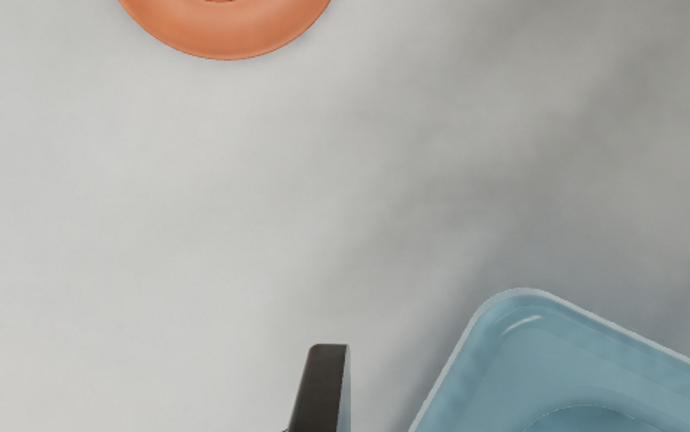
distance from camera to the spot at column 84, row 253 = 36.1 centimeters
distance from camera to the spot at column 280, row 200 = 34.8 centimeters
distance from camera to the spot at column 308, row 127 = 34.0 centimeters
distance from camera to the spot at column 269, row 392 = 36.8 centimeters
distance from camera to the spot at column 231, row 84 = 33.9 centimeters
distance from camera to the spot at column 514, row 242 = 34.4 centimeters
